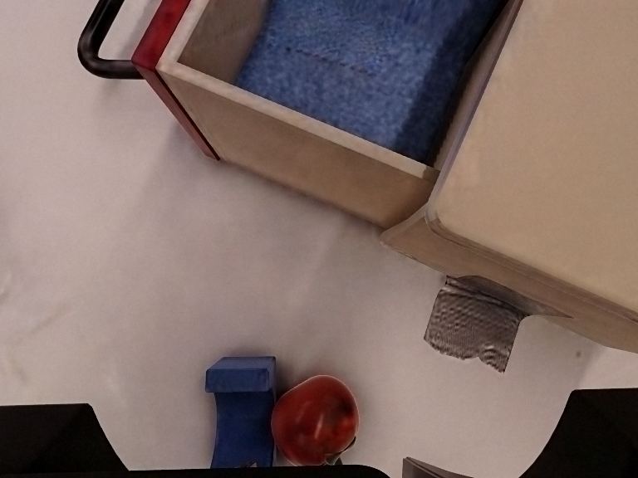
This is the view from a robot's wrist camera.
more distant: the spot at <519, 387> or the red tomato @ <305, 425>	spot at <519, 387>
the spot at <58, 162> depth from viewpoint (cm)	21
the red tomato @ <305, 425> to the spot at <303, 246> dist (cm)	9
farthest of the spot at <429, 168> and the spot at <228, 348>	spot at <228, 348>
the spot at <429, 168> ↔ the spot at <58, 162> distance (cm)	21
the spot at <303, 246> range from camera (cm)	20
measured depth of the spot at <277, 309> (cm)	20
3D dist the spot at <519, 387> to the spot at <277, 309> (cm)	14
